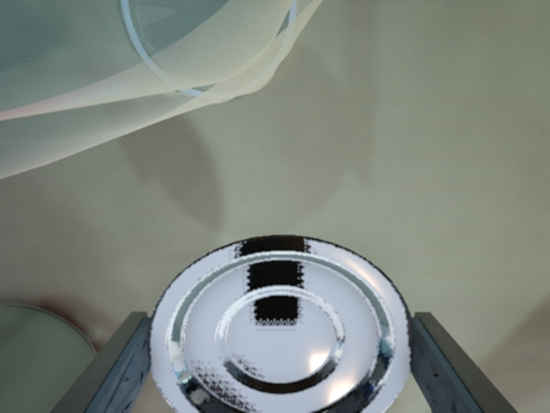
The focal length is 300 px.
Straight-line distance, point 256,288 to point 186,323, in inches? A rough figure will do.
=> It's about 1 inch.
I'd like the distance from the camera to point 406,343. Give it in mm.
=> About 83 millimetres from the camera.
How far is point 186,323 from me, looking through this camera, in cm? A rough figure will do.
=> Its depth is about 9 centimetres.
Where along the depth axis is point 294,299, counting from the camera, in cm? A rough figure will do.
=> Around 9 centimetres.
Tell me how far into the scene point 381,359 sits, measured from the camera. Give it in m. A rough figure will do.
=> Point 381,359 sits about 0.09 metres away.
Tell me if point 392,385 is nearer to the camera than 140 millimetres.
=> Yes.
